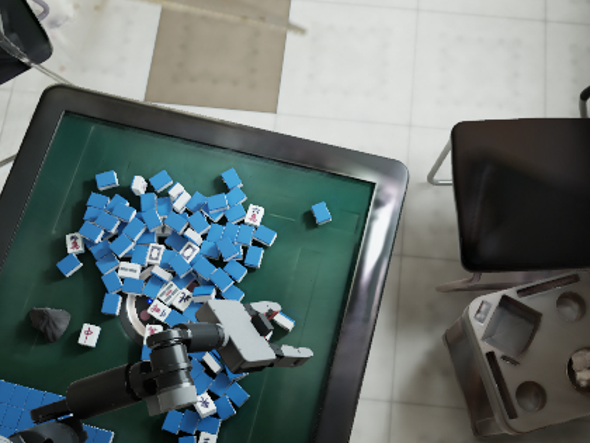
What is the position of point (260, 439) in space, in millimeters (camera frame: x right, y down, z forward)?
(-75, 478, 1542)

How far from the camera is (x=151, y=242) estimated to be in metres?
1.676

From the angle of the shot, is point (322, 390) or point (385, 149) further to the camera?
point (385, 149)

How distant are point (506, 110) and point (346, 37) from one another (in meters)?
0.677

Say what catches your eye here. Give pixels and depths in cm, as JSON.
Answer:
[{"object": "grey cloth", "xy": [54, 328], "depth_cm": 161.9}, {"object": "round panel", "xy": [136, 305], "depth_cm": 165.1}]

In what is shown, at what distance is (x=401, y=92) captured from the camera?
2.679 m

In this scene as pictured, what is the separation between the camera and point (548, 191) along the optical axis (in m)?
2.021

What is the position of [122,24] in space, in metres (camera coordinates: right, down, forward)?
(-0.670, -0.767, 2.813)

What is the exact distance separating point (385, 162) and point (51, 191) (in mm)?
820

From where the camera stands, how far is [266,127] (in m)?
2.649

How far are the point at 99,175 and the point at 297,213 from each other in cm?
48.9

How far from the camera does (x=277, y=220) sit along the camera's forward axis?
1707 mm

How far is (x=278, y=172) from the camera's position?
1.747 metres

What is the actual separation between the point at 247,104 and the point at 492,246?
1137 mm

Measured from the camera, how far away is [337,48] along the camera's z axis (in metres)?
2.749

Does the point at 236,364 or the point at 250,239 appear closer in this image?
the point at 236,364

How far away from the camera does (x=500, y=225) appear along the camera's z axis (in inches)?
78.55

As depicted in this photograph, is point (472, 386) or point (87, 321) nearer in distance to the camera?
point (87, 321)
